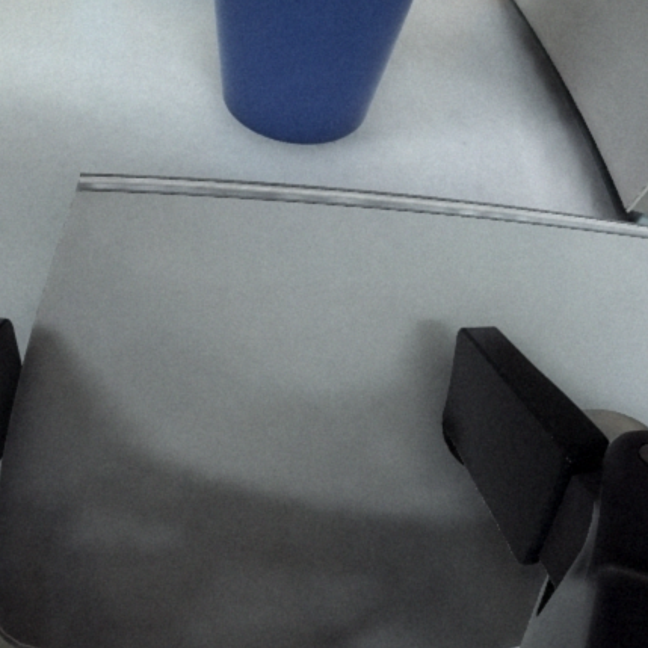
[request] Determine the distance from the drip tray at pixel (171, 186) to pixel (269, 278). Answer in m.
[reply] 0.032 meters
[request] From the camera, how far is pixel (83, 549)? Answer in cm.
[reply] 6.7 centimeters
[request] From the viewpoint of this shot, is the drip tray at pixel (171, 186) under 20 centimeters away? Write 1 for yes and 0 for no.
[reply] 1
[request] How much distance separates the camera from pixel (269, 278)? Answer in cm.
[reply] 9.6 centimeters
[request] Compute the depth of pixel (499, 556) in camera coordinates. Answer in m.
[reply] 0.078 meters
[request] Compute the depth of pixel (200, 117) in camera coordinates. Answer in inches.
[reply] 6.6 inches
